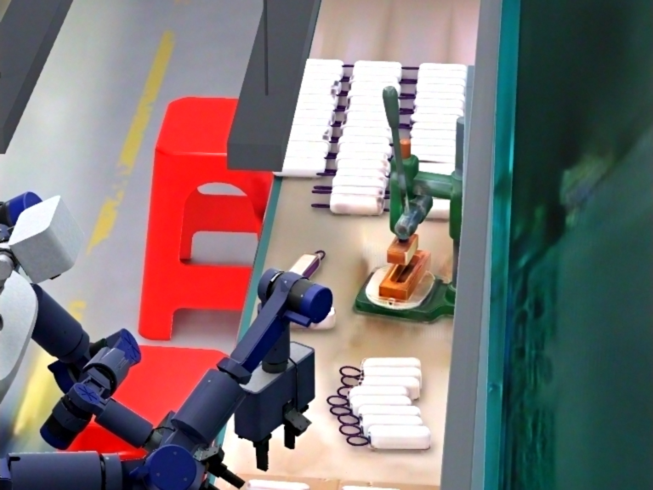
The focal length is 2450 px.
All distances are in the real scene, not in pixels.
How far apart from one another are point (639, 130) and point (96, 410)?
184.1cm

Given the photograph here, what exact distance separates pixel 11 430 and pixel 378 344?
1.503m

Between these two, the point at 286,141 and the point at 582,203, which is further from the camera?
the point at 582,203

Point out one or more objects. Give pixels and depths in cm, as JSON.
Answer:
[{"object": "white rounded block", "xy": [373, 391], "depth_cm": 426.3}, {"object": "white case", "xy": [445, 65], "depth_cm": 544.2}, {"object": "press lever", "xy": [390, 99], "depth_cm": 433.2}]

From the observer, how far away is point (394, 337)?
4.491 metres

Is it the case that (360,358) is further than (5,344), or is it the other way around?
(360,358)

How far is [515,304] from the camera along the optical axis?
15.162ft

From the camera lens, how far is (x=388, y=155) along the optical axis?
5.085m

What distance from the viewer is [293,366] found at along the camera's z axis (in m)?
3.562

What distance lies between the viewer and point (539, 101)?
538.9cm

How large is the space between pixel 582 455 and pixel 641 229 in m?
0.823

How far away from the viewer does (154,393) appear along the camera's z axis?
16.142ft

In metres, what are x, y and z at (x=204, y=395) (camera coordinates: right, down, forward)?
(-0.168, 0.208, 3.370)

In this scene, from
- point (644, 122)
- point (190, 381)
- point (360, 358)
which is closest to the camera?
point (360, 358)

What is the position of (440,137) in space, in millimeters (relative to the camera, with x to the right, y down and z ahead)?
(238, -226, 5138)

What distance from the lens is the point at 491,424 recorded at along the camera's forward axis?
4.247 m

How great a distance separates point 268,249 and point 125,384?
1.428ft

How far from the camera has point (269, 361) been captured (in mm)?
3529
